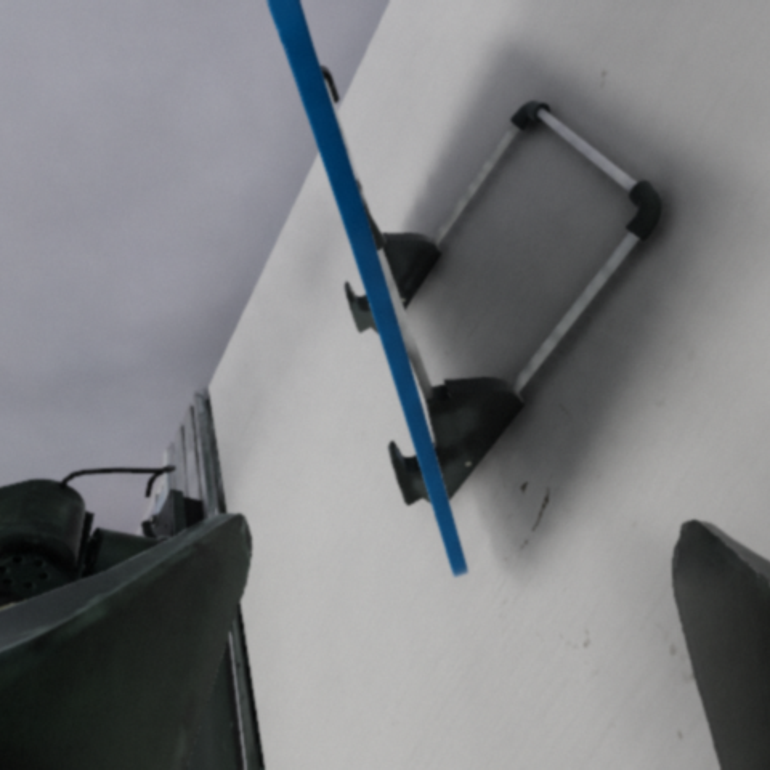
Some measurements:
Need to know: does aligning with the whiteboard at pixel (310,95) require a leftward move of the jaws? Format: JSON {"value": true}
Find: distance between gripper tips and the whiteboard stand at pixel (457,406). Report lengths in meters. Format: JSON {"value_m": 0.156}
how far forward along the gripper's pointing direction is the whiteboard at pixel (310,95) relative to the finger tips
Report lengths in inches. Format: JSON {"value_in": 2.3}
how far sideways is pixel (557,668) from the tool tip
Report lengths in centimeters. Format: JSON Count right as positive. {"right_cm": 2.9}
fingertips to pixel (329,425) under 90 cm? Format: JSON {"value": true}
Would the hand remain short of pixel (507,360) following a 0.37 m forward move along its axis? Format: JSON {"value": false}
